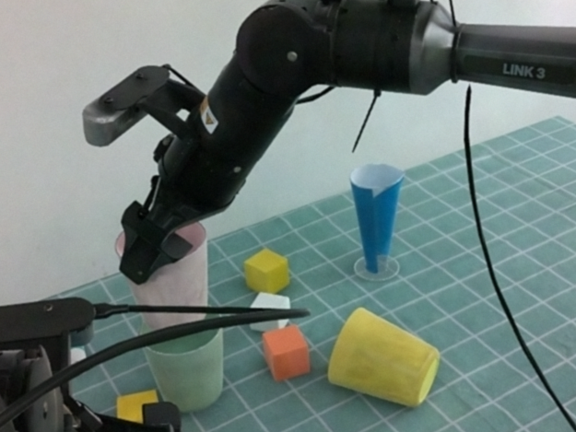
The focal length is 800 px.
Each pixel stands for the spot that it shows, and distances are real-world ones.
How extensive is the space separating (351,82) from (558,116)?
0.790 m

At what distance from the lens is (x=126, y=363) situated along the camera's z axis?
2.632 ft

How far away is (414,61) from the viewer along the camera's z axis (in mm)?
476

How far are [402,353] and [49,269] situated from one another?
1.399 feet

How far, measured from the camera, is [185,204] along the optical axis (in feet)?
1.939

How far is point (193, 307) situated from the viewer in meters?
0.470

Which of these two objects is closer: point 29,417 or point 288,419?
point 29,417

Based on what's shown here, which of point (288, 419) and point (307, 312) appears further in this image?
point (288, 419)

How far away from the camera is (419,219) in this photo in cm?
98.8

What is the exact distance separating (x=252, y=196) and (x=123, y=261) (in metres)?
0.385

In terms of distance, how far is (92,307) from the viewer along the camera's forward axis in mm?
474

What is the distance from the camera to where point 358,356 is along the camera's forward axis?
702 millimetres

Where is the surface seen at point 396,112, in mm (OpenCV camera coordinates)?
(143, -136, 1050)

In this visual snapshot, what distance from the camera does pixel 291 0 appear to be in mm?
501

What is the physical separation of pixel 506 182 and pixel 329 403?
1.504ft

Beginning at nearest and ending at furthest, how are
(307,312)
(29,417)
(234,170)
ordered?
(29,417), (307,312), (234,170)

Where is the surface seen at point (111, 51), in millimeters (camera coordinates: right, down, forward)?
(-180, -168, 826)

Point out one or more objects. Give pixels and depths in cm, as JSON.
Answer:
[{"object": "orange block", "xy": [291, 359], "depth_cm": 75.4}, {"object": "yellow cup", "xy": [372, 355], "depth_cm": 69.9}, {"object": "blue cone", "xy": [379, 266], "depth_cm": 89.0}, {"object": "yellow cube", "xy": [274, 267], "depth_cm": 86.5}]
